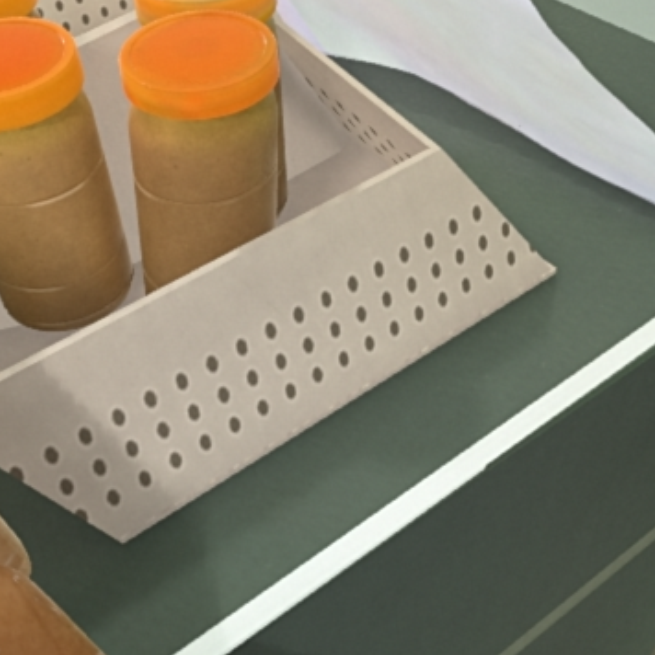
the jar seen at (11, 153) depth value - 389 mm
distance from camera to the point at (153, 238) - 418 mm
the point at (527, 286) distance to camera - 480 mm
